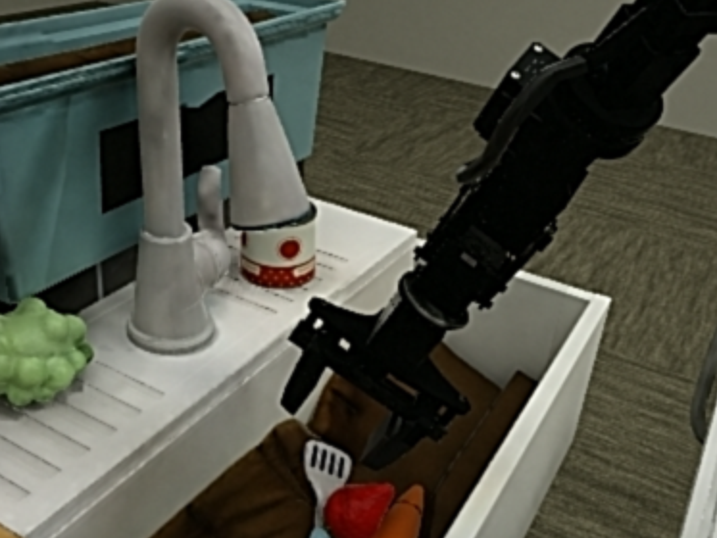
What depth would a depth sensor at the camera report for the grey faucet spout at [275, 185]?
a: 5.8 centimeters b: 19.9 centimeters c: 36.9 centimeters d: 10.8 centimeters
c
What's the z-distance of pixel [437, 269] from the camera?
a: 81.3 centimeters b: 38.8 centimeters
b
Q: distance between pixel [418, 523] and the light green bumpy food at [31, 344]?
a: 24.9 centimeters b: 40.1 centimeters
a
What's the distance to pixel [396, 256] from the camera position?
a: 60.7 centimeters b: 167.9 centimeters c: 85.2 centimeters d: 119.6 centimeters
a
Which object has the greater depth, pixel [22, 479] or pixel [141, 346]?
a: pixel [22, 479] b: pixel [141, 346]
b
